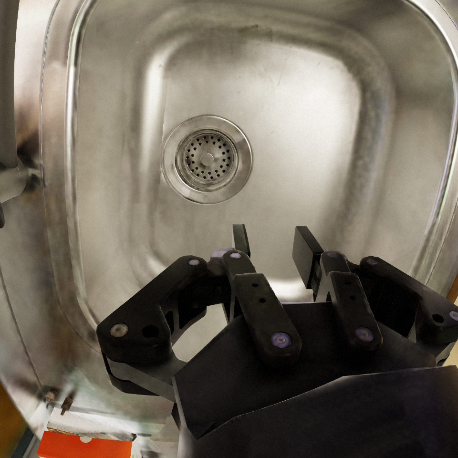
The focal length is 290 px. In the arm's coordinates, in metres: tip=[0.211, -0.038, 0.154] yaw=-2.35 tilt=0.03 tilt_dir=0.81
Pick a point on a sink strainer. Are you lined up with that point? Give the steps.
Sink strainer: pixel (206, 169)
Going straight down, the gripper lands at: (247, 171)
Gap right in the image ~ -0.056 m
Gap up in the image ~ -0.003 m
Image right, in the arm's axes = (cos(yaw), sin(yaw)) = (cos(-2.35), sin(-2.35)) = (-0.703, -0.711)
Image up, in the arm's axes = (-sin(yaw), cos(yaw)) = (0.711, -0.703)
Move = gap right * image right + gap up * image up = -0.056 * (-0.703, -0.711) + (-0.003) * (0.711, -0.703) = (0.037, 0.042) m
New position = tip + move = (0.211, -0.038) + (0.037, 0.042) = (0.248, 0.004) m
Distance to move = sqrt(0.037**2 + 0.042**2) = 0.056 m
Lined up (within 0.02 m)? 0.056 >= 0.02, so no
